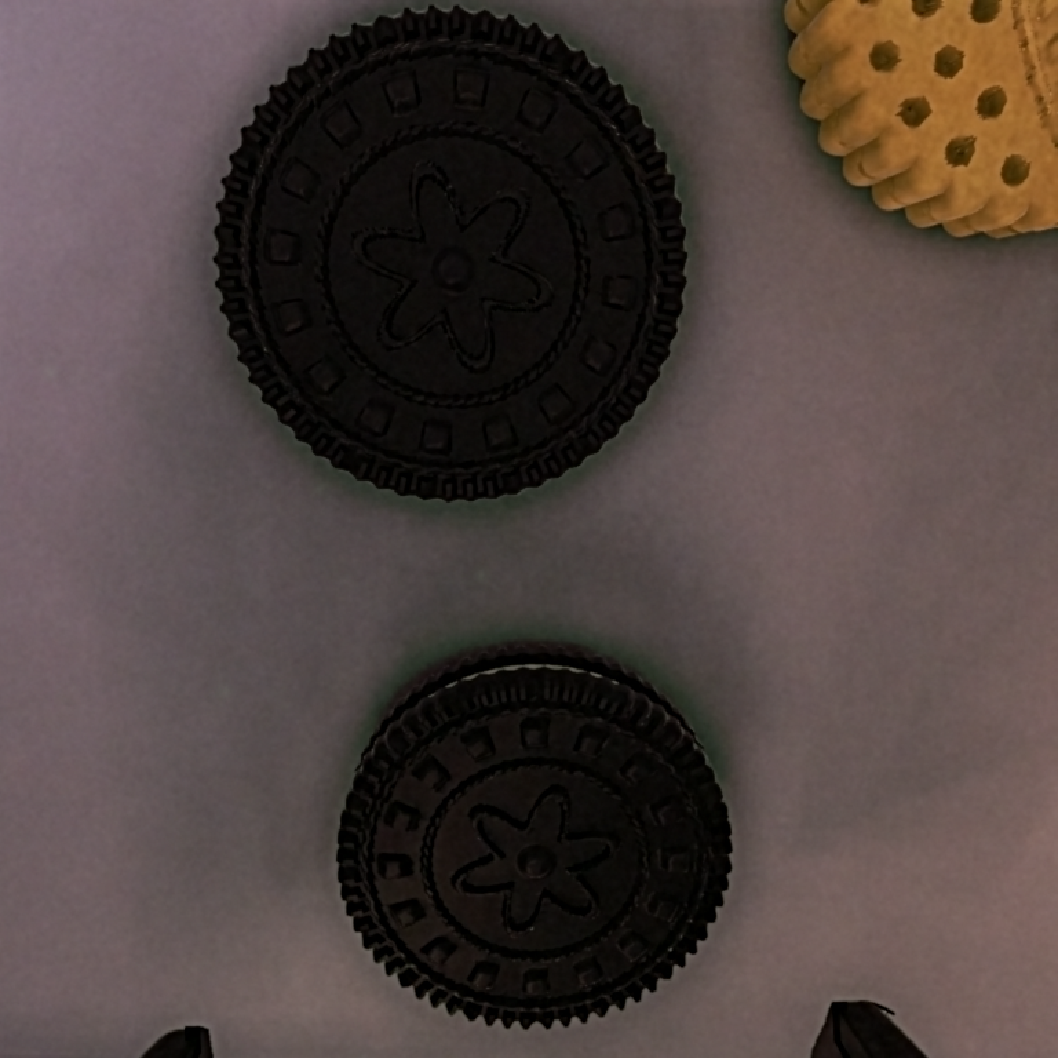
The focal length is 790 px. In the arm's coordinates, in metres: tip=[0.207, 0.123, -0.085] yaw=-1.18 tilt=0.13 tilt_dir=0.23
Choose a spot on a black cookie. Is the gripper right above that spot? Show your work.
Black cookie: at (587, 854)
Going straight down, the gripper lands at: (517, 974)
Error right in the image ≈ 0.009 m
Error up in the image ≈ 0.017 m
Image right, in the arm's axes = (cos(yaw), sin(yaw)) = (cos(-1.18), sin(-1.18)) = (0.381, -0.925)
Image up, in the arm's axes = (-sin(yaw), cos(yaw)) = (0.925, 0.381)
Move = error right × image right + error up × image up = 0.009 × (0.381, -0.925) + 0.017 × (0.925, 0.381) = (0.019, -0.002) m
Target = tip + move = (0.207, 0.123) + (0.019, -0.002) = (0.226, 0.121) m
Length of the move = √(0.019² + (-0.002)²) = 0.019 m
Lined up (within 0.02 m)? 0.019 < 0.02, so yes
